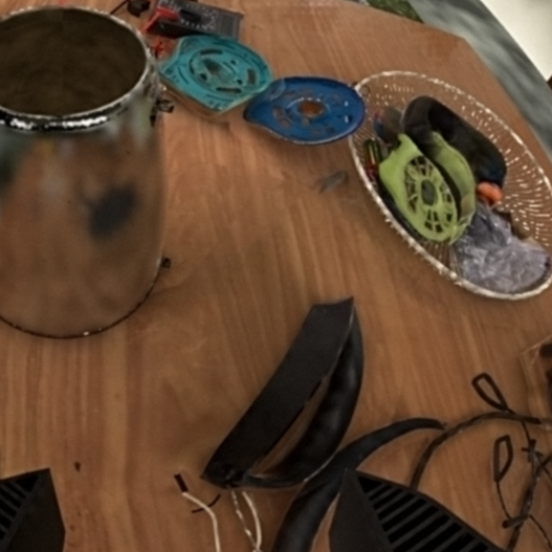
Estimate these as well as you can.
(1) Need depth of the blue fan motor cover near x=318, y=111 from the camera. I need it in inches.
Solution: About 18.0 inches.
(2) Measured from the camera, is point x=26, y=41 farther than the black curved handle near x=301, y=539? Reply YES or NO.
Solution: NO.
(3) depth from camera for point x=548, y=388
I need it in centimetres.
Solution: Its depth is about 38.9 centimetres.
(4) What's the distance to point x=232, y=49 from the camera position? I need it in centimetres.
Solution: Its depth is about 47.6 centimetres.
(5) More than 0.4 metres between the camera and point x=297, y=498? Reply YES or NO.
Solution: NO.
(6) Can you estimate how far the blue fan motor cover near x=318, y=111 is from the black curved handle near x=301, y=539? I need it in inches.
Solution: ~15.9 inches
